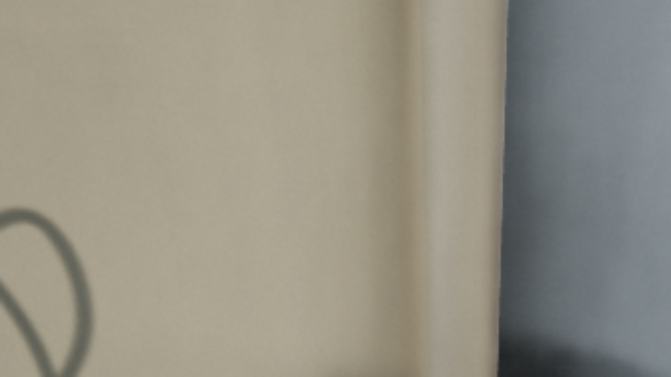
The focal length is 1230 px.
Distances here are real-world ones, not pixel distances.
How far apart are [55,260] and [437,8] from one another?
0.04m

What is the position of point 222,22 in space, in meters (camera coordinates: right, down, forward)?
(-0.007, -0.010, 0.077)

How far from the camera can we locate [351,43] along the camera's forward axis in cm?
7.6

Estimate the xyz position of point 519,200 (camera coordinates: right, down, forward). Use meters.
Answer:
(0.014, 0.001, 0.092)

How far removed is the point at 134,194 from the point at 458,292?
2.7 cm

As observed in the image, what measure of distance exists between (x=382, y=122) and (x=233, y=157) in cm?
1.1

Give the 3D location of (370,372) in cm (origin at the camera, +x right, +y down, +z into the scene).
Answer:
(0.3, 1.4, 9.3)

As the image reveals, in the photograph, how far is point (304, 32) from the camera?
7.6 cm

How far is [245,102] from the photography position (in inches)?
3.16

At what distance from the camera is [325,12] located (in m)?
0.07

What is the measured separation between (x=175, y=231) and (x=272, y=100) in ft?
0.05

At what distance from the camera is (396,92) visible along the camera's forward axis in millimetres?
75

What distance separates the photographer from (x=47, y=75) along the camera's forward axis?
81mm

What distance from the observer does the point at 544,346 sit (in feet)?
0.33

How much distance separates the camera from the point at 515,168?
90 millimetres

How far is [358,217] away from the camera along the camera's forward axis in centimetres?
8.4
